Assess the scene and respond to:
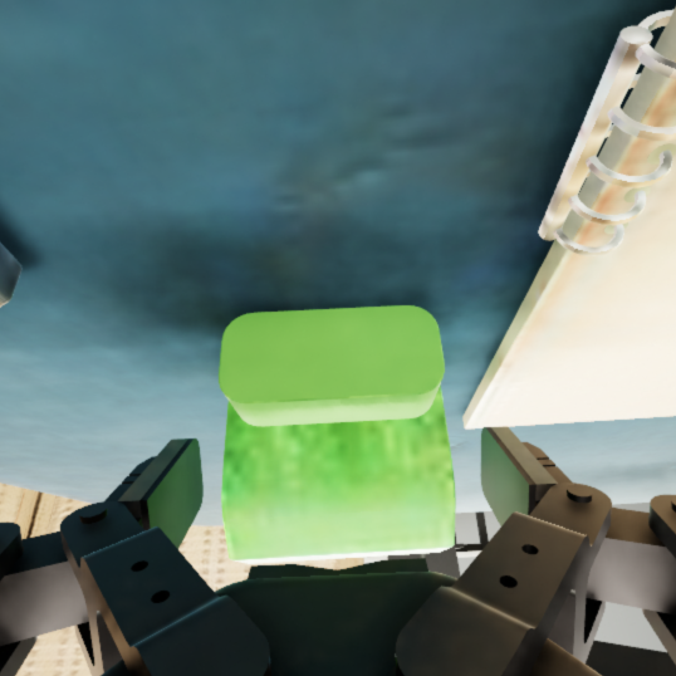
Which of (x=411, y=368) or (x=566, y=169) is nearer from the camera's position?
(x=566, y=169)

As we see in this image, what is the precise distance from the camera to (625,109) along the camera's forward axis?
0.238ft

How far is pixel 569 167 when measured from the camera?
0.257 ft

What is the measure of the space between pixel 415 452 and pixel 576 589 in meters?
0.057

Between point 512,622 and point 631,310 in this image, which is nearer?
point 512,622

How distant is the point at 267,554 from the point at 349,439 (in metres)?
0.038

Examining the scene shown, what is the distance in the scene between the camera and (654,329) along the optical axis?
134 mm

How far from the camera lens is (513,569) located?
2.80 inches

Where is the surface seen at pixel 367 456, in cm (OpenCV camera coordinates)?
(0.8, 3.2, 13.0)

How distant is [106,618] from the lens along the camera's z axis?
7.1 cm

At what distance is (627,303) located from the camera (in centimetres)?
11.9

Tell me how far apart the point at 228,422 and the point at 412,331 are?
58 mm

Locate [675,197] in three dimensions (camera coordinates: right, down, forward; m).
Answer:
(0.062, -0.026, 0.084)

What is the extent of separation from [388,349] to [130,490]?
0.070 meters

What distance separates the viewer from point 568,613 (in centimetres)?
7.8

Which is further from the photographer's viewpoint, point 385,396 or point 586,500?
point 385,396

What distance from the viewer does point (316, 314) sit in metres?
0.128
